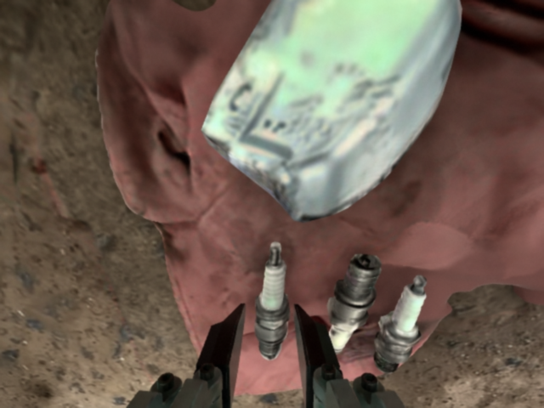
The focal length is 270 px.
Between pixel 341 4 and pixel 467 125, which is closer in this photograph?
pixel 341 4

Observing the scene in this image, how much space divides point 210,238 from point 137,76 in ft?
0.265

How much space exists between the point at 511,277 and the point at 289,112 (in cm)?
14.4

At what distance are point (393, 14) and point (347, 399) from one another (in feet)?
0.365

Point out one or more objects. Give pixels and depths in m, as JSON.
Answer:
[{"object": "spark plug", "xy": [342, 316], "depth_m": 0.137}, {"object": "silvery cover", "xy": [342, 93], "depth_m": 0.086}]

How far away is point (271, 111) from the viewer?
0.300 feet

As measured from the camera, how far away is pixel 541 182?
0.370 feet

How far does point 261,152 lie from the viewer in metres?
0.095

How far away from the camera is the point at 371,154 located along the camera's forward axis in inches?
3.68

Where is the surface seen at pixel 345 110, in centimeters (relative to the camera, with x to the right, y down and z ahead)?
(2.4, -3.0, 8.7)

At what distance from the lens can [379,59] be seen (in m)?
0.082

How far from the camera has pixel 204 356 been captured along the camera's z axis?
0.105 m

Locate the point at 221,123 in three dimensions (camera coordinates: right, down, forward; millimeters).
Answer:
(-18, -29, 96)

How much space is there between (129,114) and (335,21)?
0.296 feet

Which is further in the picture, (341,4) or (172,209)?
(172,209)

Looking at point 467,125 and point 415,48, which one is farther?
point 467,125

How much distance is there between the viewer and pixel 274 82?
0.089 meters

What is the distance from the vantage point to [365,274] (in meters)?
0.123
